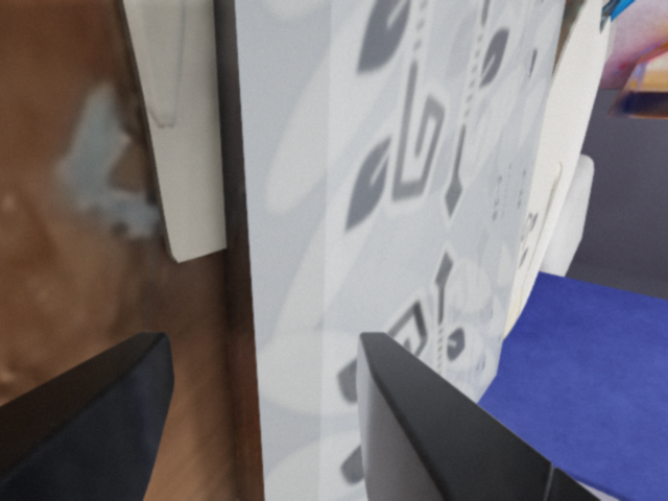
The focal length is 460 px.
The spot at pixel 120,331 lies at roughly 106 mm from the camera.
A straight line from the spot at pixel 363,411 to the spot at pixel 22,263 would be 70 mm long.
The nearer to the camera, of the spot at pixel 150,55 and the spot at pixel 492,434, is the spot at pixel 492,434.
